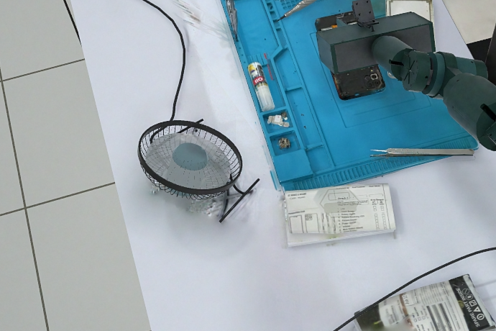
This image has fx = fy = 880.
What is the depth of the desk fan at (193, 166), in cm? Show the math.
Physical size ≈ 11.8 cm
Edge pixels: (174, 193), (219, 131)
Size in the image = √((219 - 174)² + (193 - 131)²) = 77 px
Distance = focal length × physical size / size in the image = 880 × 11.8 / 77 = 134.9 cm
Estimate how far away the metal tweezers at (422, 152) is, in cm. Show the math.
Physical size ≈ 12.9 cm
Edge pixels: (387, 152), (474, 152)
Size in the image = 474 - 387 = 87 px
Distance = focal length × physical size / size in the image = 880 × 12.9 / 87 = 130.5 cm
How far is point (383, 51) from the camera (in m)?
1.17
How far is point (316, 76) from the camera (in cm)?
140.3
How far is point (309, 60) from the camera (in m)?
1.42
